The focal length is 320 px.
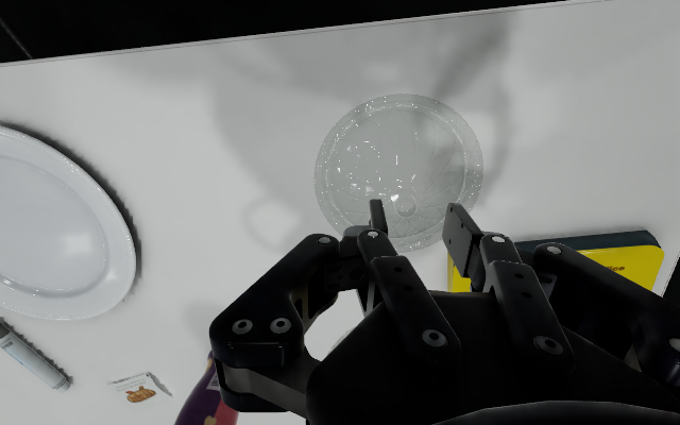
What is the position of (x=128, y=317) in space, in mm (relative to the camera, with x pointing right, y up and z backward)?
(-212, -105, -325)

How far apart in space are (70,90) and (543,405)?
1.021 ft

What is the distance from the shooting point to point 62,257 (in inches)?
11.57

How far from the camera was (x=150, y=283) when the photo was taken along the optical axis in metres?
0.30

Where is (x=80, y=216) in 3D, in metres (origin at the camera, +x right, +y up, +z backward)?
(-0.220, -0.003, -0.274)

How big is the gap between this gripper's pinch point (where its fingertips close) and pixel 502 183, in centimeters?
11.8

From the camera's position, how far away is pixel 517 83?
8.63 inches

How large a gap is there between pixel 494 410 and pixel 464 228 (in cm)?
10.6

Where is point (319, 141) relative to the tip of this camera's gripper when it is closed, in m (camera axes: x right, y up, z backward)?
(-0.054, 0.055, -0.068)

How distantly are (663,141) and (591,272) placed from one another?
0.21 metres

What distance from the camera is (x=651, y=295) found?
9.7cm

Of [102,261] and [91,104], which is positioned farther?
[102,261]

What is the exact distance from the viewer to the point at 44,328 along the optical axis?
33.6 cm

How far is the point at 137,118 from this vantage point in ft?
0.78

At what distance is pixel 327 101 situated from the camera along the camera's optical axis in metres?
0.23

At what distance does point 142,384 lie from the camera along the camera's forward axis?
1.190ft

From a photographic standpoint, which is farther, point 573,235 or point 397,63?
point 573,235

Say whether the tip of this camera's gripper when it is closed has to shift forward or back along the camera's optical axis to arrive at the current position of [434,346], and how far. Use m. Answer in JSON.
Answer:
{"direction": "back", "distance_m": 0.101}

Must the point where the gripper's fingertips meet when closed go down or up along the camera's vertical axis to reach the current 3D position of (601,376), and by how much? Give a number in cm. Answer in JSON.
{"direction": "down", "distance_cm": 3.5}

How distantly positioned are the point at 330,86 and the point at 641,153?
0.23 m

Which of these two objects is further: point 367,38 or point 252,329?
point 367,38

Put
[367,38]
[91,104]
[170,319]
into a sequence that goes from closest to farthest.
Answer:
[367,38] < [91,104] < [170,319]

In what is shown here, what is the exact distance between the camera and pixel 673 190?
24.7 centimetres

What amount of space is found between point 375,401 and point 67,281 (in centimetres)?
35.6

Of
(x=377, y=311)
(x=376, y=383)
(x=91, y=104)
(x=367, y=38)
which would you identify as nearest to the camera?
(x=376, y=383)

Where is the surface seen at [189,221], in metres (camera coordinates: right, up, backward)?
(-0.127, -0.008, -0.275)

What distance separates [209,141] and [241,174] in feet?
0.11
